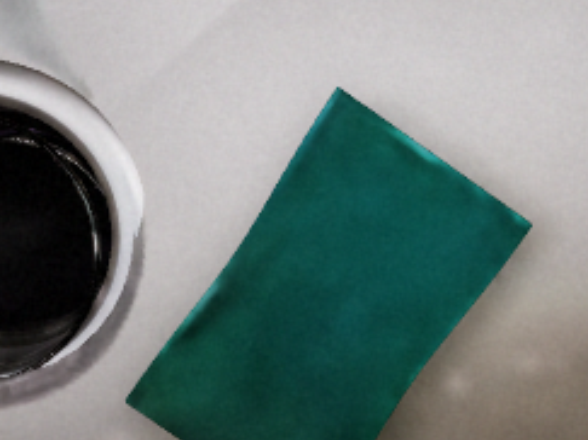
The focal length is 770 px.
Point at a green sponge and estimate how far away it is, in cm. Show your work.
Pixel: (381, 296)
Edge pixels: (237, 248), (419, 372)
Size in pixels = √((419 − 237)² + (372 − 248)²) = 220 px
Physical size ≈ 6.4 cm
Depth = focal length × physical size ÷ size in pixels = 770 × 6.4 ÷ 220 = 22.4 cm
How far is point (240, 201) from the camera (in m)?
0.247
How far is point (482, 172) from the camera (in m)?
0.242
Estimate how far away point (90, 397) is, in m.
0.254
